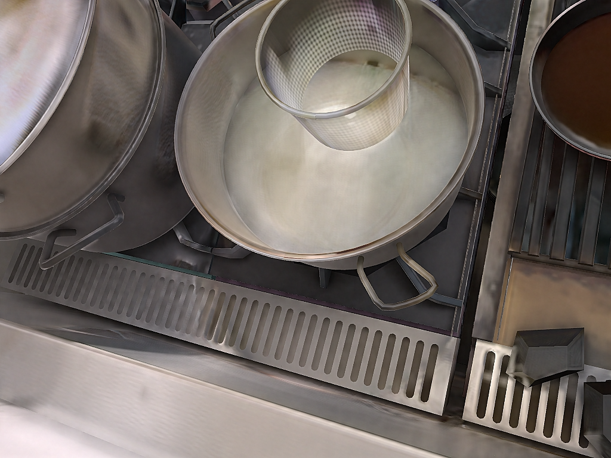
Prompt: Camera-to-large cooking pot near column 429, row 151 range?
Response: 50.9 centimetres

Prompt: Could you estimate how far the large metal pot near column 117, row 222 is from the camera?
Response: 47.1 centimetres

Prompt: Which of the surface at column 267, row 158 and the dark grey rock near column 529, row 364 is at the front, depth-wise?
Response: the dark grey rock near column 529, row 364

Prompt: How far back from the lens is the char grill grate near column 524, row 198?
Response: 51.4 centimetres

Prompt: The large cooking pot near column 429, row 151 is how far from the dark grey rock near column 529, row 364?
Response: 22.4 centimetres

